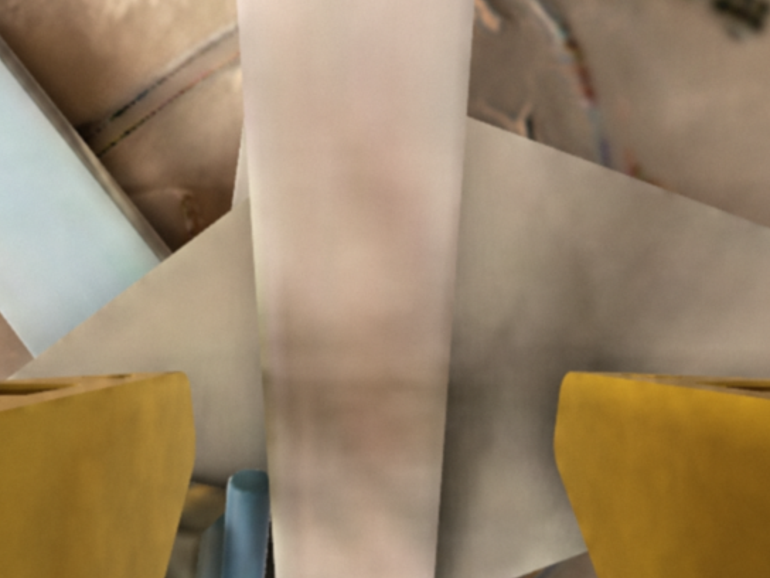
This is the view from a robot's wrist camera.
Which is more near to the fingers, point x=739, y=296 or point x=656, y=169? -> point x=739, y=296
How far left or right of the fingertips is point x=707, y=207 (inches)? -> right: 2.1
How far must I push the gripper forward so the fingertips line up with point x=707, y=207 (inches)? -> 0.6
